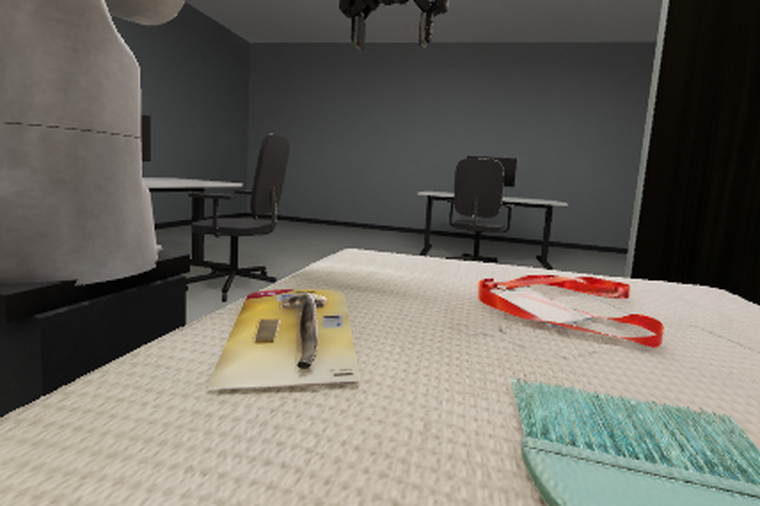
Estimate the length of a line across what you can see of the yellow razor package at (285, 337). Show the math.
True size ≈ 9.2 cm
Opposite edges: (227, 340), (351, 334)
Apparent size = √((351 - 227)² + (340 - 334)²) = 124 px
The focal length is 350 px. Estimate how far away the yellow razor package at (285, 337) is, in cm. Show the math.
Distance = focal length × true size / apparent size = 350 × 9.2 / 124 = 26.0 cm
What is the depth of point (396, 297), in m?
0.395
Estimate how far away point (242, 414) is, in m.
0.190
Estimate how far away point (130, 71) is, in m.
0.354
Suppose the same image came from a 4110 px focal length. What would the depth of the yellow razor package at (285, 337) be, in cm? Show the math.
Distance = focal length × true size / apparent size = 4110 × 9.2 / 124 = 304.9 cm
